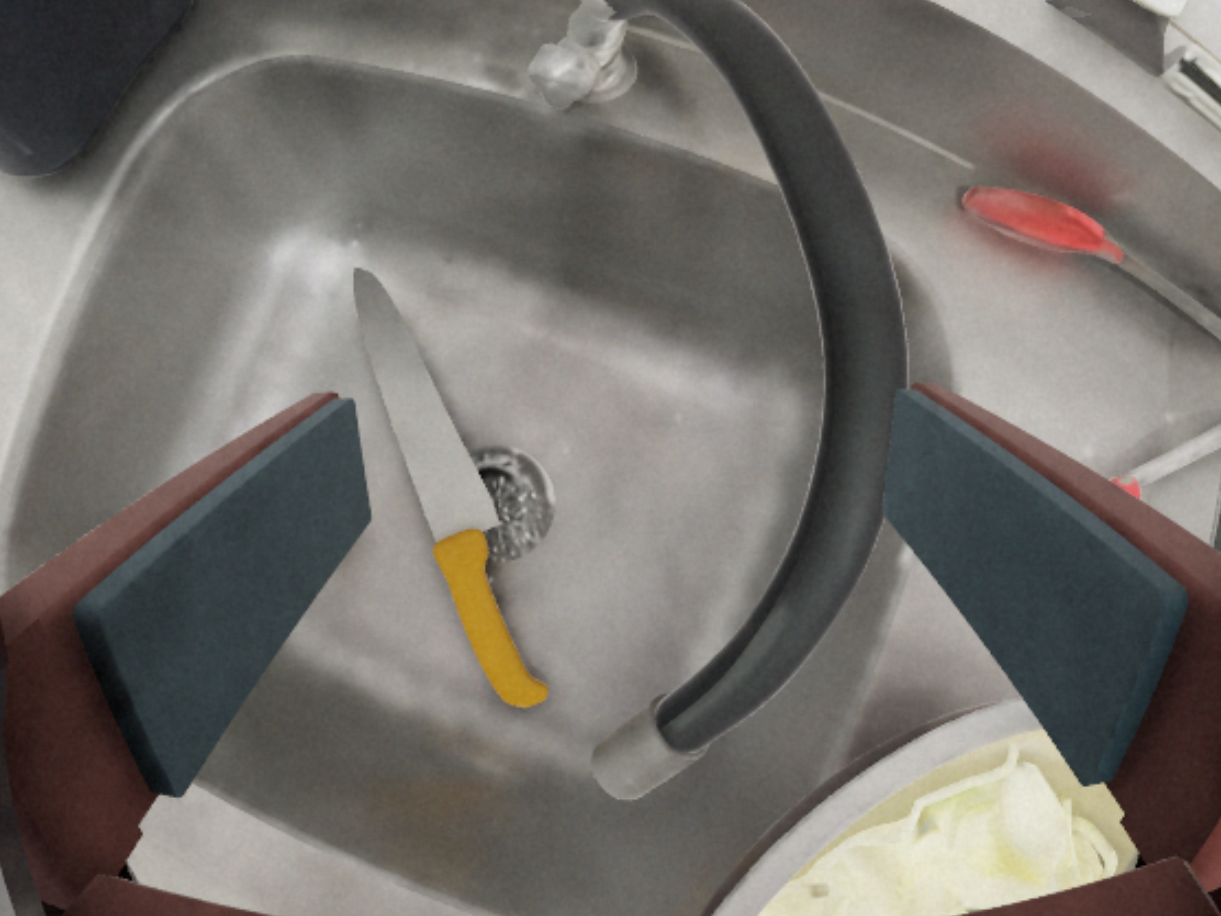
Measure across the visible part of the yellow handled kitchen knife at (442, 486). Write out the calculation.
Actual size ≈ 5.3 cm
Edge pixels: (417, 495), (480, 475)
Size in the image = √((480 − 417)² + (495 − 475)²) = 66 px
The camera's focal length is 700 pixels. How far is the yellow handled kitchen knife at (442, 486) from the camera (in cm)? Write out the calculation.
Distance = focal length × actual size / size in the image = 700 × 5.3 / 66 = 56.2 cm
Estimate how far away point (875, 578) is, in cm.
36.1
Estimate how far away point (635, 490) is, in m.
0.562
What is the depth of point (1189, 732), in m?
0.036
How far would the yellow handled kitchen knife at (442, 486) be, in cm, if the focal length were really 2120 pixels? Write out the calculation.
Distance = focal length × actual size / size in the image = 2120 × 5.3 / 66 = 170.2 cm
